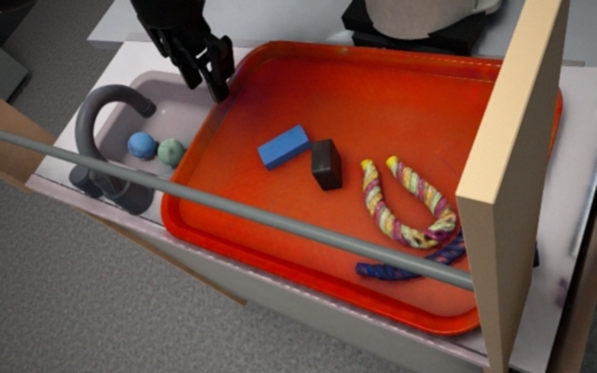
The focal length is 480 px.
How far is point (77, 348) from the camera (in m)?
1.486
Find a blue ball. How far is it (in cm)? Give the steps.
Position in the image: (136, 144)
Edge pixels: (132, 136), (151, 154)
Apparent size = √((151 − 132)² + (154 − 136)²) = 26 px
Real size ≈ 3.9 cm
Distance from the camera = focal length × real size / apparent size = 480 × 3.9 / 26 = 72.0 cm
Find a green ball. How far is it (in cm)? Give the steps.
Position in the image: (173, 153)
Edge pixels: (162, 161), (180, 142)
Apparent size = √((180 − 162)² + (161 − 142)²) = 26 px
Real size ≈ 3.9 cm
Distance from the camera = focal length × real size / apparent size = 480 × 3.9 / 26 = 72.0 cm
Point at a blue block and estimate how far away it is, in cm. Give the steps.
Position in the image: (274, 158)
Edge pixels: (262, 160), (306, 135)
Apparent size = √((306 − 262)² + (160 − 135)²) = 51 px
Real size ≈ 6.1 cm
Distance from the camera = focal length × real size / apparent size = 480 × 6.1 / 51 = 57.4 cm
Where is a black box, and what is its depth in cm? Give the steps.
Position in the image: (322, 158)
Edge pixels: (324, 139), (328, 190)
Apparent size = √((328 − 324)² + (190 − 139)²) = 51 px
Real size ≈ 5.6 cm
Distance from the camera = focal length × real size / apparent size = 480 × 5.6 / 51 = 52.7 cm
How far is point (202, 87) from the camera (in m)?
0.707
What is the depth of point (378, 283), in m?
0.469
